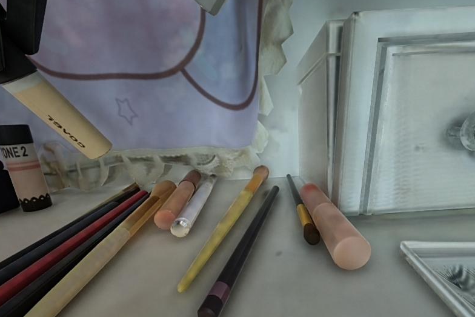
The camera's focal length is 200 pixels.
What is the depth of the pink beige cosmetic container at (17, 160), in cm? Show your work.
Real size ≈ 5.8 cm
Edge pixels: (16, 144), (38, 210)
Size in the image = sqrt((38 - 16)^2 + (210 - 144)^2) = 70 px
Distance = focal length * real size / size in the image = 200 * 5.8 / 70 = 16.6 cm
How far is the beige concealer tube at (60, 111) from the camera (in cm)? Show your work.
Real size ≈ 1.7 cm
Edge pixels: (49, 125), (69, 101)
Size in the image = sqrt((69 - 49)^2 + (125 - 101)^2) = 31 px
Distance = focal length * real size / size in the image = 200 * 1.7 / 31 = 11.0 cm
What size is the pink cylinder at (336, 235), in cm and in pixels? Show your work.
Real size ≈ 3.8 cm
Edge pixels: (313, 210), (363, 265)
Size in the image = sqrt((363 - 313)^2 + (265 - 210)^2) = 74 px
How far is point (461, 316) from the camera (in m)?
0.065
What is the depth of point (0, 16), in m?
0.094
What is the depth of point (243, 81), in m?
0.197
